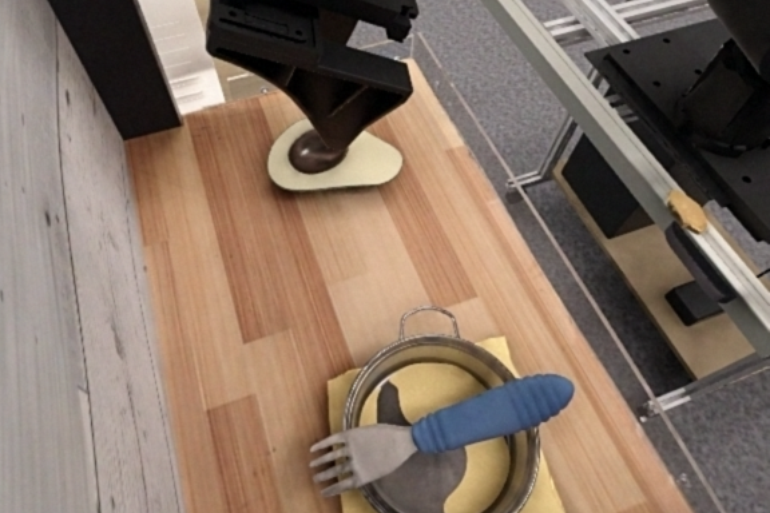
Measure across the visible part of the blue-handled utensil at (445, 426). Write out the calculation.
Real size ≈ 12.0 cm
Endpoints: (341, 462), (573, 383)
Apparent size = √((573 − 341)² + (462 − 383)²) = 245 px
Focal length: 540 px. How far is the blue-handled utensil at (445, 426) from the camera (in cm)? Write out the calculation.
Distance from the camera = focal length × real size ÷ apparent size = 540 × 12.0 ÷ 245 = 26.4 cm
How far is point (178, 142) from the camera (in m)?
0.42
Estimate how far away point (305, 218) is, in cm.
38.1
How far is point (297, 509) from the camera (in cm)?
28.3
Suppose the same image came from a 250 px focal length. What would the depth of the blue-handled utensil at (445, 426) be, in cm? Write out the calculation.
Distance from the camera = focal length × real size ÷ apparent size = 250 × 12.0 ÷ 245 = 12.2 cm
